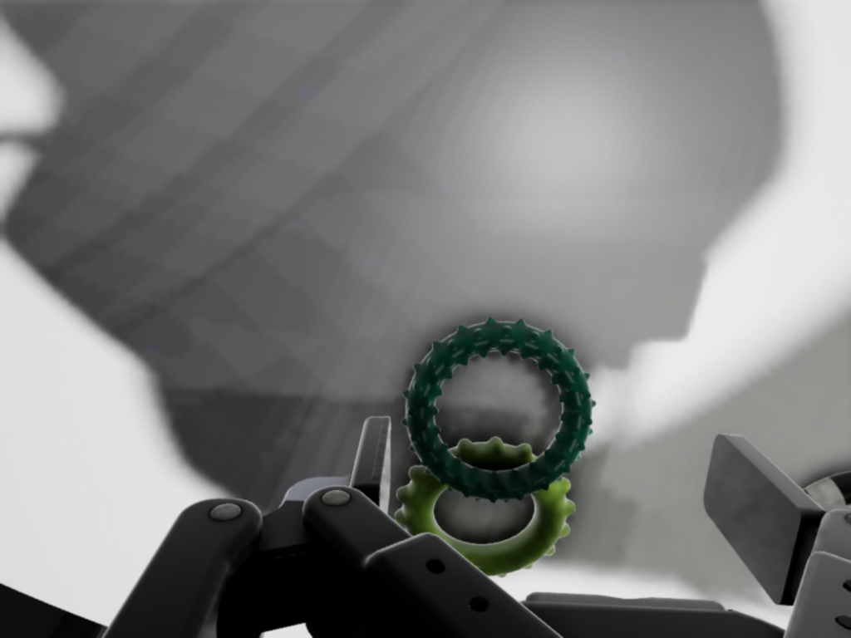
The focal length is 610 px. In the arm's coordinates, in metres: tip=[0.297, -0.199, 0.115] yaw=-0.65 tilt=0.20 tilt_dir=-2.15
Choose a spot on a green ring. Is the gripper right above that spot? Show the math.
Green ring: at (519, 340)
Spot straight below the gripper: (521, 364)
Gap right in the image ≈ -0.003 m
Gap up in the image ≈ 0.014 m
Image right, in the arm's axes = (cos(yaw), sin(yaw)) = (cos(-0.65), sin(-0.65)) = (0.796, -0.605)
Image up, in the arm's axes = (-sin(yaw), cos(yaw)) = (0.605, 0.796)
Move = gap right × image right + gap up × image up = -0.003 × (0.796, -0.605) + 0.014 × (0.605, 0.796) = (0.006, 0.013) m
New position = tip + move = (0.297, -0.199) + (0.006, 0.013) = (0.303, -0.186) m
Length of the move = √(0.006² + 0.013²) = 0.014 m
Lined up (within 0.02 m)? 0.014 < 0.02, so yes
